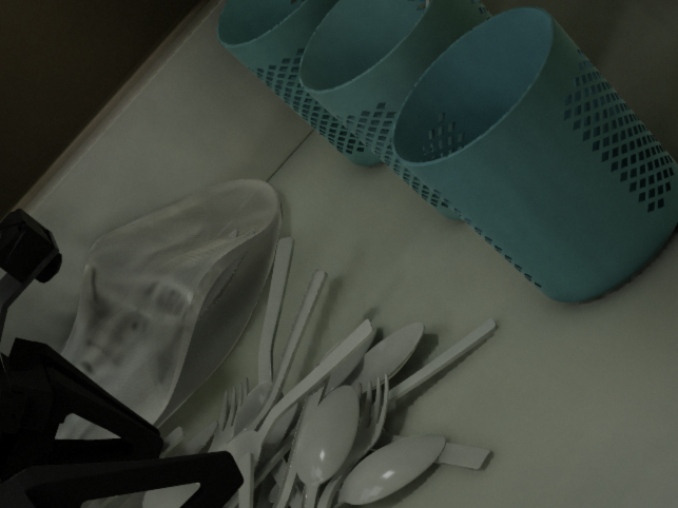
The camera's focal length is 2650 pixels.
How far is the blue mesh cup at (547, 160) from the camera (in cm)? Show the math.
Actual span ≈ 13.7 cm
Endpoints: (440, 53), (648, 261)
Apparent span = √((648 - 440)² + (261 - 53)²) = 294 px
Depth = focal length × actual span / apparent span = 2650 × 13.7 / 294 = 123.5 cm
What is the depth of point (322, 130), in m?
1.435
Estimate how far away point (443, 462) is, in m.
1.209
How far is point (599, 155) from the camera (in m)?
1.164
